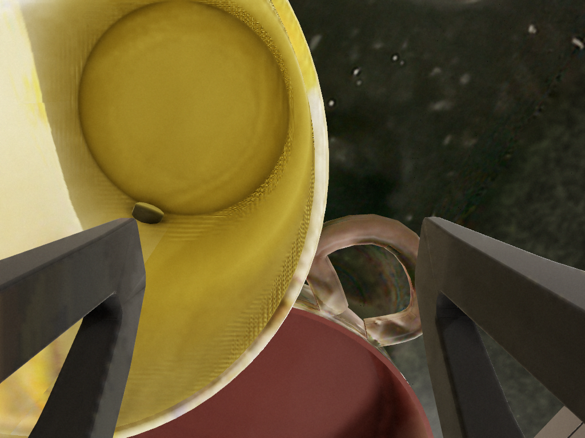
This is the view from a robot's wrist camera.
I'd like the distance from the camera to the point at (308, 299).
(1) 21.8 cm
(2) 30.6 cm
2
Could you estimate how much farther the point at (241, 408) is from the camera than the point at (191, 145)?
(1) 16.4 cm
(2) 7.7 cm
2
How far do you reckon the point at (241, 408) is from the point at (200, 209)?
(1) 15.5 cm
(2) 5.6 cm
(3) 11.1 cm
(4) 7.9 cm
1
depth check: the point at (413, 307) beyond the point at (91, 349)?
(1) Yes
(2) No
1
How far back from the lens is the point at (253, 65)?
(1) 28.7 cm
(2) 13.1 cm
(3) 62.6 cm
(4) 6.0 cm
1
what's the real distance the point at (413, 307) to the point at (191, 145)
(1) 53.6 cm
(2) 14.8 cm
(3) 28.2 cm
(4) 7.8 cm
2
